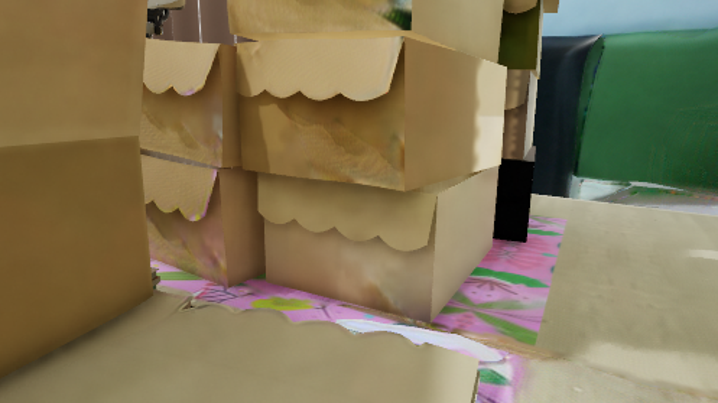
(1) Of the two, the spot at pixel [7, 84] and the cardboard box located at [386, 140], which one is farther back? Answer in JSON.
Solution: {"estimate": "cardboard box located at [386, 140]"}
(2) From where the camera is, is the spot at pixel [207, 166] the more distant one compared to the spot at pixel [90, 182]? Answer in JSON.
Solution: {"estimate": true}
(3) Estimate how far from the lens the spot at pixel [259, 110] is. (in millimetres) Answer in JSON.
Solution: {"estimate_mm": 246}
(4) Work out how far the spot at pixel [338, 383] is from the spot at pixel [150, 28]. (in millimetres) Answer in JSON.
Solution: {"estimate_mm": 356}
